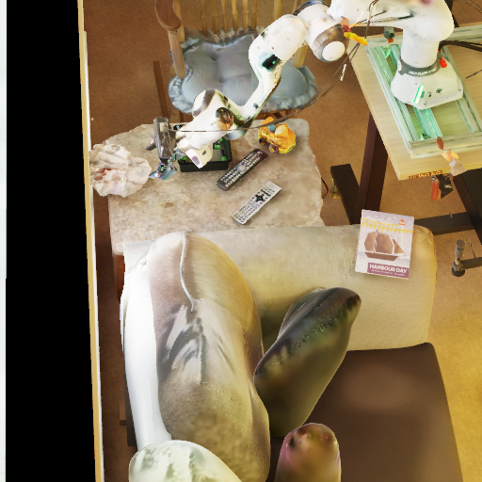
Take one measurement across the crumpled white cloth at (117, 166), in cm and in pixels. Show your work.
Actual size ≈ 16.0 cm
Edges: (99, 195), (127, 150)
Size in the image = √((127 − 99)² + (195 − 150)²) = 53 px
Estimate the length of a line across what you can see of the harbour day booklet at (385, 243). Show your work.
Actual size ≈ 15.3 cm
Edges: (358, 240), (411, 247)
Size in the image = √((411 − 358)² + (247 − 240)²) = 53 px
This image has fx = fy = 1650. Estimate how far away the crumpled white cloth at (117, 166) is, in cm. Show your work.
Depth = focal length × actual size ÷ size in the image = 1650 × 16.0 ÷ 53 = 498.1 cm
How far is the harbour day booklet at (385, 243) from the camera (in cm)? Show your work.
Depth = focal length × actual size ÷ size in the image = 1650 × 15.3 ÷ 53 = 476.3 cm
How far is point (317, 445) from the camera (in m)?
4.26
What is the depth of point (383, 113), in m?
5.10
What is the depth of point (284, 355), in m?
4.41
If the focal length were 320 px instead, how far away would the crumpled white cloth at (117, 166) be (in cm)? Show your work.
Depth = focal length × actual size ÷ size in the image = 320 × 16.0 ÷ 53 = 96.6 cm
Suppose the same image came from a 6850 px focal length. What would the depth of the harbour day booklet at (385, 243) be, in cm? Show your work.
Depth = focal length × actual size ÷ size in the image = 6850 × 15.3 ÷ 53 = 1977.5 cm
